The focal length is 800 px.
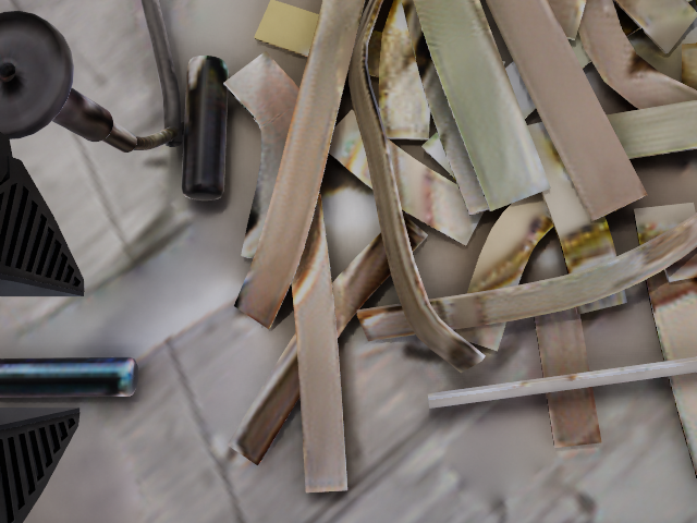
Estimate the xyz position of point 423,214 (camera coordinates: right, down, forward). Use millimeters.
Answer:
(22, -14, 237)

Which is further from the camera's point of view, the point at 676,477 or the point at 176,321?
the point at 176,321

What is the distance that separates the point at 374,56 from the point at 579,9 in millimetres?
64

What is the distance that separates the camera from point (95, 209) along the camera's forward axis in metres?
0.253

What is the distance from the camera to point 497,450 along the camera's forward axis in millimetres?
228

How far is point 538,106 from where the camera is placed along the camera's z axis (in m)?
0.238

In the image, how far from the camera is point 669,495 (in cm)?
22.1

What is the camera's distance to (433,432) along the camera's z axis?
0.230m

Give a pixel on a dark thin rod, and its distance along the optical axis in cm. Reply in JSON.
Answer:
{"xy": [87, 368], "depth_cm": 23.3}

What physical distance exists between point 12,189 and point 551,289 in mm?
137

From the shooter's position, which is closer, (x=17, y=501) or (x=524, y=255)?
(x=17, y=501)

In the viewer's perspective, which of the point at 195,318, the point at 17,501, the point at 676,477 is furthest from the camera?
the point at 195,318

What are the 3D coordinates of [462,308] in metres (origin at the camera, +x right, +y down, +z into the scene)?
(0.032, 0.013, 0.223)

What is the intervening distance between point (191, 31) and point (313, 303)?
10.2cm

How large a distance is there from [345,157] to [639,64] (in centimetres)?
9.1

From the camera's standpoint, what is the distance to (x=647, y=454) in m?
0.224

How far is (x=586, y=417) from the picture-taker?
0.225 metres

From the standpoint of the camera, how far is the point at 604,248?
0.230m
